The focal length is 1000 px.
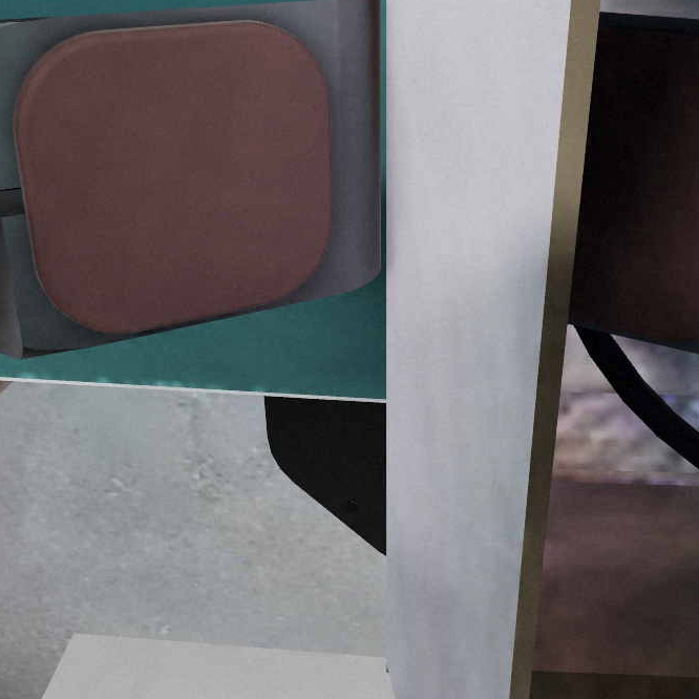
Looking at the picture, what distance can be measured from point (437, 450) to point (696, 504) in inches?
4.17

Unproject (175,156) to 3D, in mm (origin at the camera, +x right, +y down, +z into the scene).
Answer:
(-17, -19, 98)

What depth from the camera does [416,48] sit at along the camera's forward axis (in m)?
0.093

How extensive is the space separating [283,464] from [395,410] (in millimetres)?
757

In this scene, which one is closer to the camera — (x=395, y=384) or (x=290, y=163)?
(x=290, y=163)

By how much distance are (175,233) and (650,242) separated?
47 mm

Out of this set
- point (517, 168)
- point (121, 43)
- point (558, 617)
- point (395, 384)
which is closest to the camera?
point (517, 168)

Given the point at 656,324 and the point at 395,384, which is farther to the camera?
the point at 395,384

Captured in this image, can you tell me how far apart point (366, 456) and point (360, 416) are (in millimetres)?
41

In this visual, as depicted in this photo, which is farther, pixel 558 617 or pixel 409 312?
pixel 558 617

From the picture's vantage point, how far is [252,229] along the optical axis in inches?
4.12

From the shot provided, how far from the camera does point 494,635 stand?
8.4cm

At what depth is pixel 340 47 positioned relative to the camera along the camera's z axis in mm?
104

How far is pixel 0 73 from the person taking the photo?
9.0cm

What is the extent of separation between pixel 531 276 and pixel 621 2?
0.048 meters

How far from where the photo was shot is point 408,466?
4.70 inches

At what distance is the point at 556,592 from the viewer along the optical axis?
17.0 centimetres

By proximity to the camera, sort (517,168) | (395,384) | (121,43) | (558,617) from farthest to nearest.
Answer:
(558,617)
(395,384)
(121,43)
(517,168)

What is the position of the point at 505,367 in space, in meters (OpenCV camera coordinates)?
(0.011, 0.001, 0.073)

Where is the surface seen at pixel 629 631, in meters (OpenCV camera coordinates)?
(0.046, 0.046, 0.162)

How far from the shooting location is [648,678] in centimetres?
15.4

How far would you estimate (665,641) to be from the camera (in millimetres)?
160

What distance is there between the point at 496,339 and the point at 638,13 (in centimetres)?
3.9
